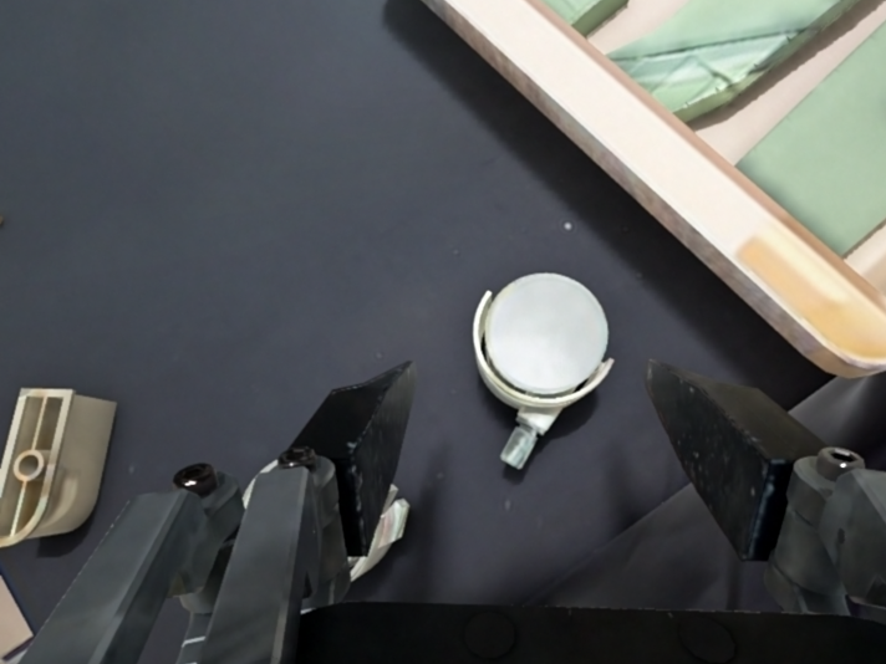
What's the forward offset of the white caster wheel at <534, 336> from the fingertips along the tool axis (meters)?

0.027 m.

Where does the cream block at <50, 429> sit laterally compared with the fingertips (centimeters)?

Left 17.9 cm.

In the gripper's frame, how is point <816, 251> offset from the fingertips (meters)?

Right 0.096 m / up 0.028 m / forward 0.036 m.

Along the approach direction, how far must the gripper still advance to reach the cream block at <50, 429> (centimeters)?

2.7 cm.

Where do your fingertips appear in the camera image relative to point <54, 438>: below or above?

Above.

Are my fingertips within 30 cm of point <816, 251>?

Yes.

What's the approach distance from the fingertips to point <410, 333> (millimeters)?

66 mm.

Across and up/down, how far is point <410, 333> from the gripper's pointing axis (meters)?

Left 0.046 m / down 0.013 m.

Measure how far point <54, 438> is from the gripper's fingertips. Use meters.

0.187 m.

